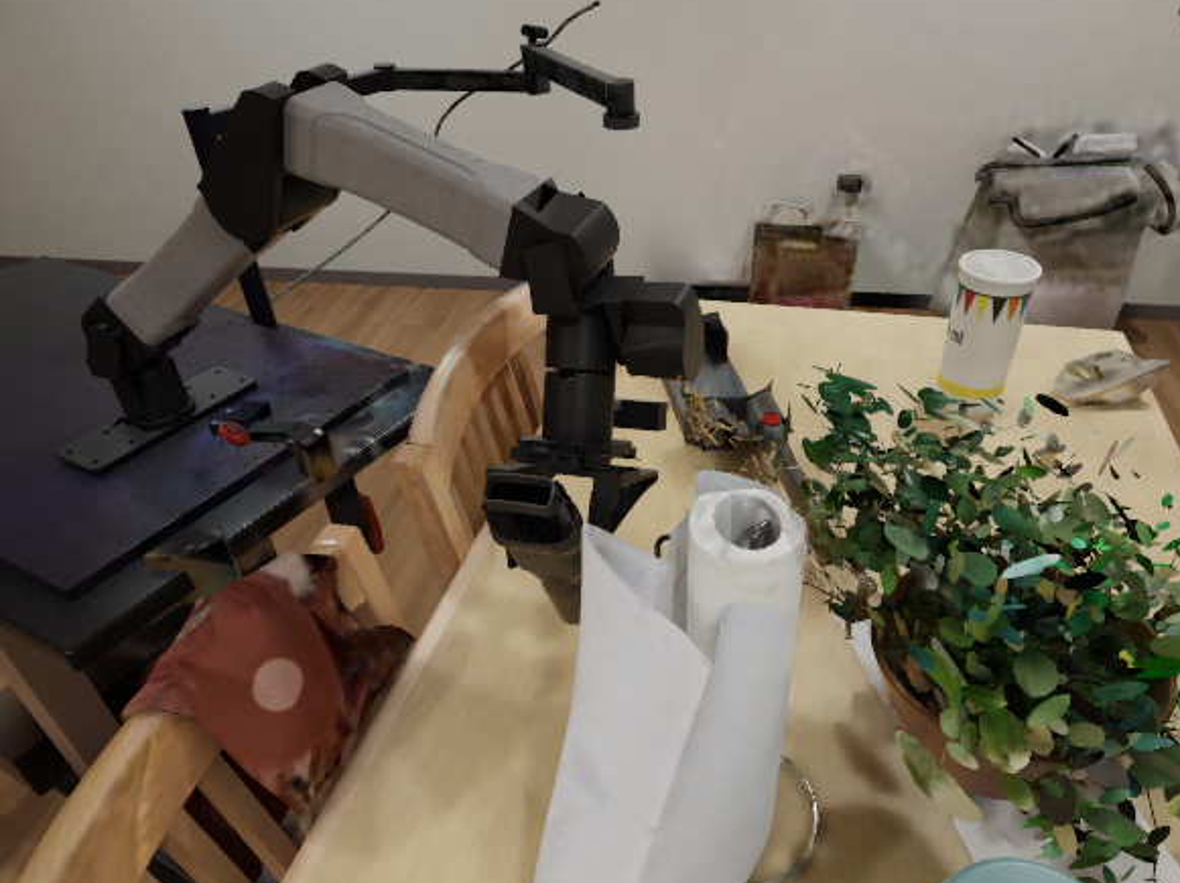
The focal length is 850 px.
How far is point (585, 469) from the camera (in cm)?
64.4
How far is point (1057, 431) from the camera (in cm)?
100.8
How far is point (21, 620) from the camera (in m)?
0.696
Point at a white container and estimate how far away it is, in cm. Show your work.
Pixel: (971, 356)
Edge pixels: (948, 320), (1017, 342)
Size in the image = √((1017 − 948)² + (342 − 320)²) = 72 px
Actual size ≈ 8.1 cm
Distance = focal length × actual size / size in the image = 850 × 8.1 / 72 = 95.6 cm
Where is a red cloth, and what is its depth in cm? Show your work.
Pixel: (332, 666)
Edge pixels: (191, 613), (365, 730)
Size in the image = √((365 − 191)² + (730 − 613)²) = 210 px
Actual size ≈ 16.3 cm
Distance = focal length × actual size / size in the image = 850 × 16.3 / 210 = 66.0 cm
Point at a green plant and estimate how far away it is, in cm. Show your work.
Pixel: (1081, 689)
Edge pixels: (897, 744), (1143, 521)
Size in the image = √((1143 − 897)² + (744 − 521)²) = 332 px
Actual size ≈ 21.2 cm
Distance = focal length × actual size / size in the image = 850 × 21.2 / 332 = 54.3 cm
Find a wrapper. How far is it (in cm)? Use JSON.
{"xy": [1097, 388], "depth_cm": 103.6}
